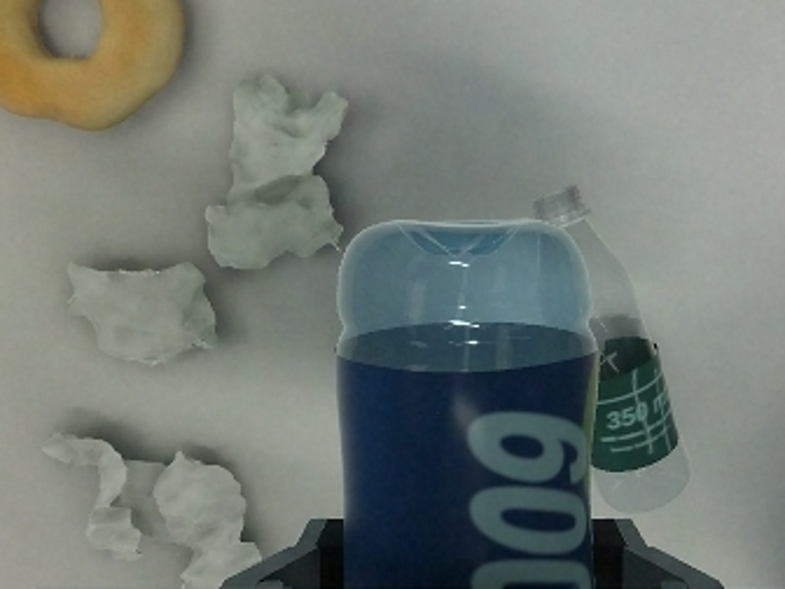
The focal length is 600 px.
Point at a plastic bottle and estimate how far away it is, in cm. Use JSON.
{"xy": [428, 377], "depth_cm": 12.7}
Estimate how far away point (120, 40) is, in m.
0.29
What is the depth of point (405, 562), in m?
0.13
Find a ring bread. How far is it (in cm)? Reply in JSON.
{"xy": [89, 101], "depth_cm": 29.1}
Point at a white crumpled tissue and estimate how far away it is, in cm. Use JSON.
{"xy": [160, 319], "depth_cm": 31.6}
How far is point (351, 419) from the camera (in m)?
0.14
